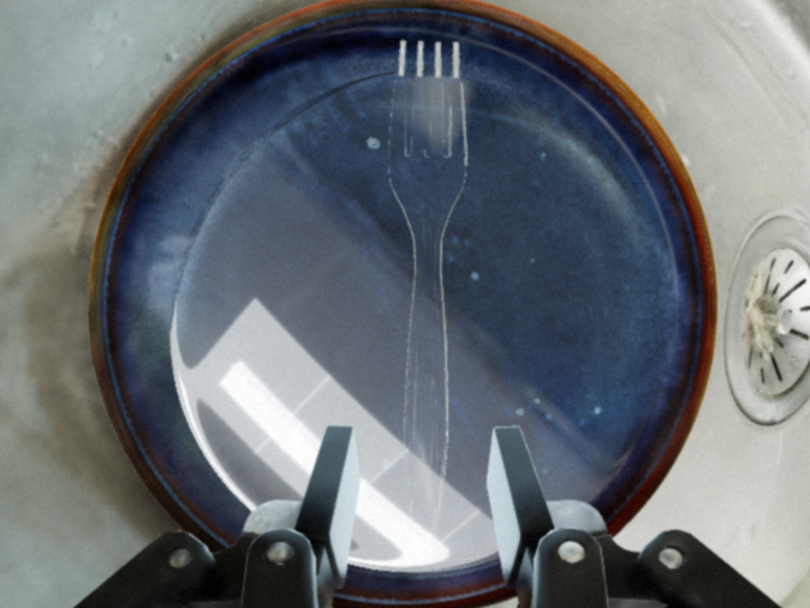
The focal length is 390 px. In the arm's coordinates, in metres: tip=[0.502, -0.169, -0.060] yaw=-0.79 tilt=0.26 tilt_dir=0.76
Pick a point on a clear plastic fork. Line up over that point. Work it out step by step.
Clear plastic fork: pixel (426, 322)
Where the gripper would land: (423, 435)
Gap right in the image ~ 0.001 m
Gap up in the image ~ 0.035 m
Image right, in the arm's axes = (cos(yaw), sin(yaw)) = (cos(-0.79), sin(-0.79)) = (0.704, -0.710)
Image up, in the arm's axes = (-sin(yaw), cos(yaw)) = (0.710, 0.704)
Move = gap right * image right + gap up * image up = 0.001 * (0.704, -0.710) + 0.035 * (0.710, 0.704) = (0.026, 0.024) m
Target = tip + move = (0.502, -0.169) + (0.026, 0.024) = (0.528, -0.145) m
Distance to move = sqrt(0.026**2 + 0.024**2) = 0.035 m
Lined up before the move (within 0.02 m)? 0.035 >= 0.02, so no
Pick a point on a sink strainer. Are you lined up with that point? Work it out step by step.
Sink strainer: pixel (781, 332)
Where the gripper would land: (423, 435)
Gap right in the image ~ 0.198 m
Gap up in the image ~ 0.024 m
Image right, in the arm's axes = (cos(yaw), sin(yaw)) = (cos(-0.79), sin(-0.79)) = (0.704, -0.710)
Image up, in the arm's axes = (-sin(yaw), cos(yaw)) = (0.710, 0.704)
Move = gap right * image right + gap up * image up = 0.198 * (0.704, -0.710) + 0.024 * (0.710, 0.704) = (0.156, -0.124) m
Target = tip + move = (0.502, -0.169) + (0.156, -0.124) = (0.658, -0.293) m
Distance to move = sqrt(0.156**2 + (-0.124)**2) = 0.199 m
Lined up (within 0.02 m)? 0.199 >= 0.02, so no
